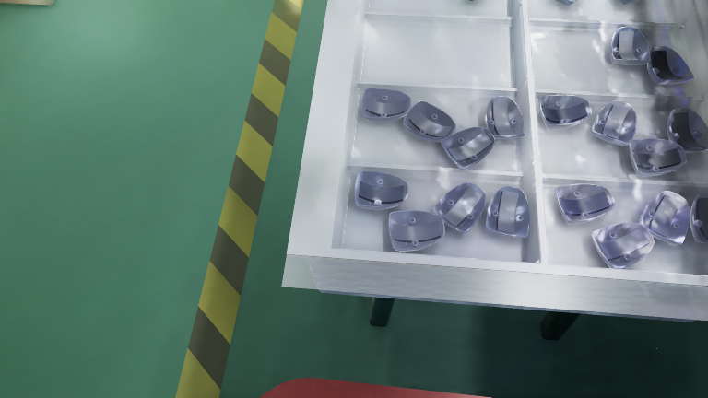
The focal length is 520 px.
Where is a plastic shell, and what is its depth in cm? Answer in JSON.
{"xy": [645, 153], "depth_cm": 45.3}
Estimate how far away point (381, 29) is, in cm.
53.9
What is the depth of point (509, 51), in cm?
51.9
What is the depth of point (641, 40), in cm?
50.4
